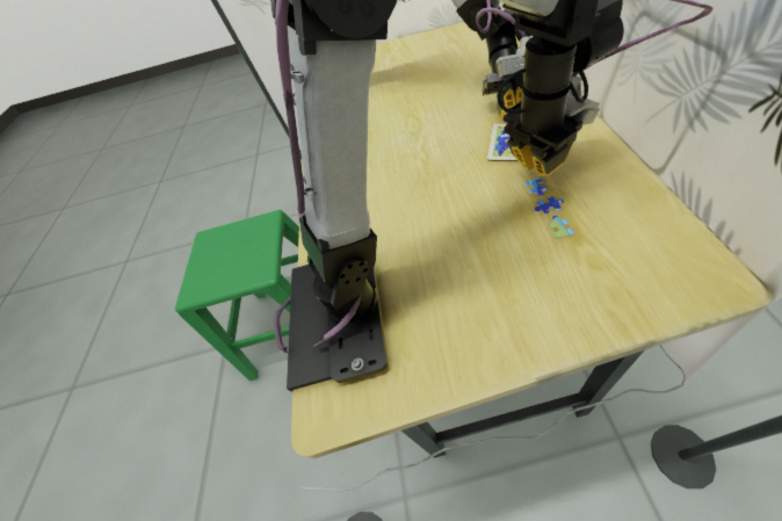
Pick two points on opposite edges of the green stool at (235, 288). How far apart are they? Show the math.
Actual size ≈ 42.8 cm
Edges: (218, 351), (257, 214)
Apparent size = √((257 - 218)² + (351 - 214)²) = 142 px
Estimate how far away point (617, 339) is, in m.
0.41
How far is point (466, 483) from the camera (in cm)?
94.4
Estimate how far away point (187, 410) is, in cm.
120.0
